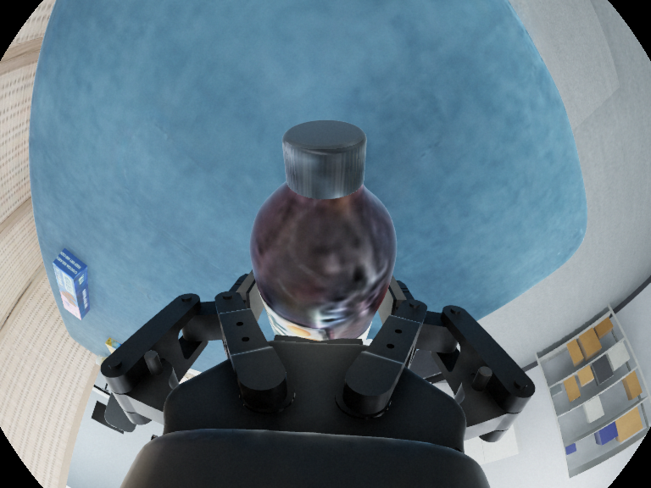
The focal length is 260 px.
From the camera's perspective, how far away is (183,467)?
0.75 inches

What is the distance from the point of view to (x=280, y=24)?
129 millimetres

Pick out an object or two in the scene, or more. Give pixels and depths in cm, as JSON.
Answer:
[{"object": "dark brown bottle", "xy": [313, 268], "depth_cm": 8.6}]

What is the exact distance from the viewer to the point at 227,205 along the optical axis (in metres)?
0.230

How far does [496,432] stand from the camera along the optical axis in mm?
55

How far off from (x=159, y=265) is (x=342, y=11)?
13.39 inches

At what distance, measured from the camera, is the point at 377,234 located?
93 millimetres

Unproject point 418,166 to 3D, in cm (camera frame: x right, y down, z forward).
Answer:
(7.7, -6.5, 19.8)

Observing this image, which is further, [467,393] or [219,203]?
[219,203]

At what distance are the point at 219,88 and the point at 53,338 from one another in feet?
4.045

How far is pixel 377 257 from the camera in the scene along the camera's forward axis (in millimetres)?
92

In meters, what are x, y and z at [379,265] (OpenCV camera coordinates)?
(0.020, 0.008, 0.093)

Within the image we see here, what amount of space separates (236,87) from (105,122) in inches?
5.82

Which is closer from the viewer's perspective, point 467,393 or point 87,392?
point 467,393

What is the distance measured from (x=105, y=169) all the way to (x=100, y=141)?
0.112 feet

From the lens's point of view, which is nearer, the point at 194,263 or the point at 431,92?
the point at 431,92

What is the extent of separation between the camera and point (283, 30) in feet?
0.435

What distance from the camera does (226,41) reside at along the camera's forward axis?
135 millimetres
